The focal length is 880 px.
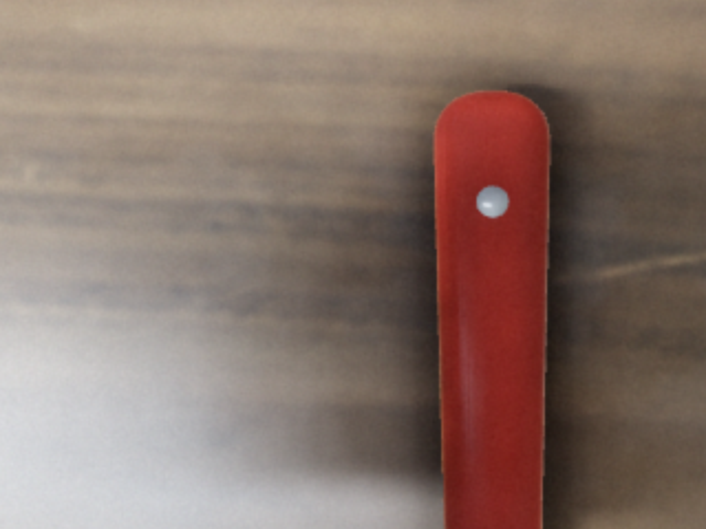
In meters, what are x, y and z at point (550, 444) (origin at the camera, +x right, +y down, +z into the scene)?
(0.030, 0.027, 0.132)

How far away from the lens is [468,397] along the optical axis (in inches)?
4.76

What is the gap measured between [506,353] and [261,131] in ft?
0.16

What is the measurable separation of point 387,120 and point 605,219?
3.6 cm

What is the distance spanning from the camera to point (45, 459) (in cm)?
14.1

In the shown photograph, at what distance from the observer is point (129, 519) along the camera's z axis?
5.52 inches

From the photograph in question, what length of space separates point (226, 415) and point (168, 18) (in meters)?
0.06

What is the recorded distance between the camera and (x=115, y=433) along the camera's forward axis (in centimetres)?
14.0

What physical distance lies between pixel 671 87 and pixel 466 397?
0.06m

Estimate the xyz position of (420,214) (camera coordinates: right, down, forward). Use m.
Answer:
(0.010, -0.008, 0.132)

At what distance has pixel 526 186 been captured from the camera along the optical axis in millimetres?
118

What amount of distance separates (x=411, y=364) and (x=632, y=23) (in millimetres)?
62

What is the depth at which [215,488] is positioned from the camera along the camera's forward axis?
0.14m

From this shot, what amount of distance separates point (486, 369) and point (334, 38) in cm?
5.4

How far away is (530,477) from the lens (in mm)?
121

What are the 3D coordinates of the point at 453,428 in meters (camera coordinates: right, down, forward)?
(0.014, 0.023, 0.122)

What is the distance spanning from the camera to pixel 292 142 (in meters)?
0.13

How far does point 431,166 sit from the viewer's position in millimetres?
132
